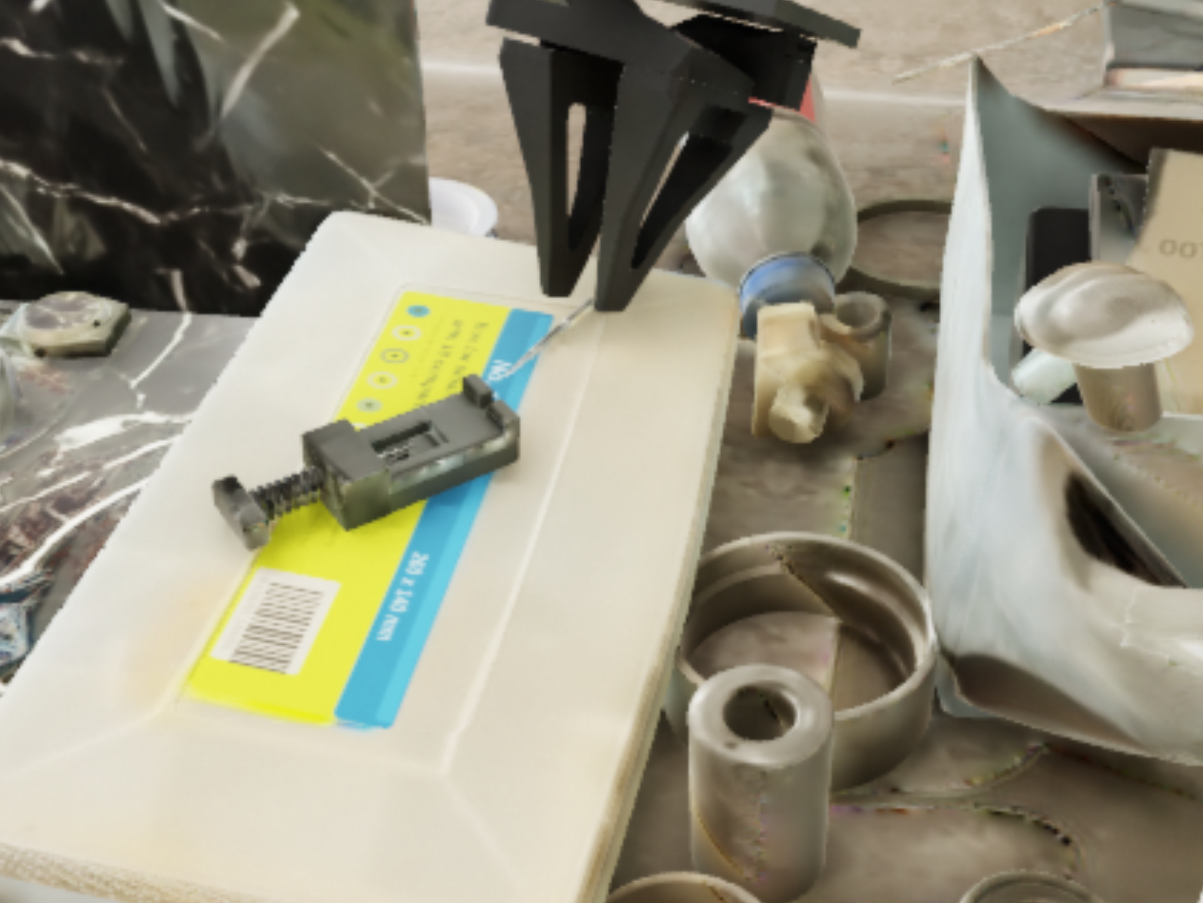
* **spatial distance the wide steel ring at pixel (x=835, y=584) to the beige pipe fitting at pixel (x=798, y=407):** 7.4 cm
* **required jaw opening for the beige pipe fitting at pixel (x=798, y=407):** 3.5 cm
